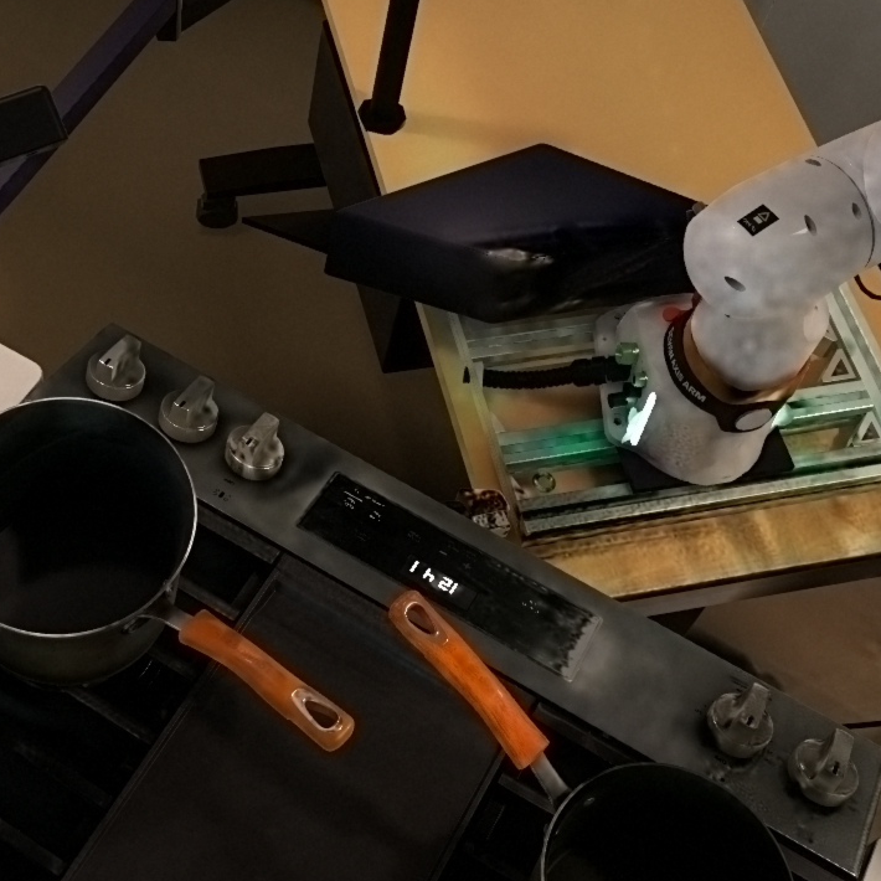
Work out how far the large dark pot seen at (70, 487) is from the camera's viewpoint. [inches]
47.9 inches
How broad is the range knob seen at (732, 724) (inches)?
2.1 inches
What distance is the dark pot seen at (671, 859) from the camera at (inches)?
43.5 inches
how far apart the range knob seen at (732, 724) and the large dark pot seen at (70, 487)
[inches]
21.7 inches
